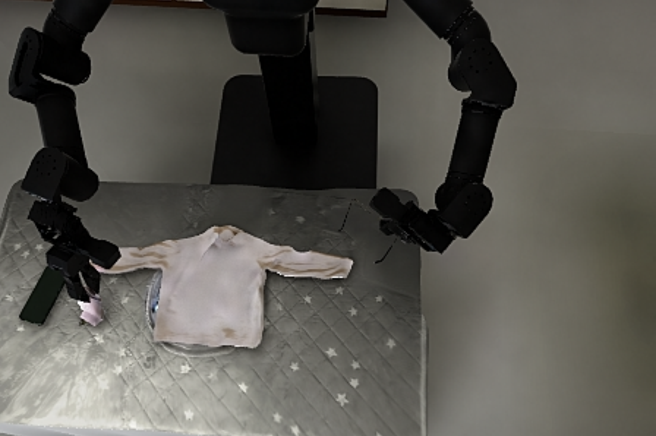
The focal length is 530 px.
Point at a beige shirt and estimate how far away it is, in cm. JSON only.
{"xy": [208, 290], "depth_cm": 136.9}
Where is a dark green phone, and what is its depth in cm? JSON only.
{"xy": [41, 293], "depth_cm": 136.8}
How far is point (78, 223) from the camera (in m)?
1.082
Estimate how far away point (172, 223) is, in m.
1.444
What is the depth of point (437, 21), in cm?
100.8
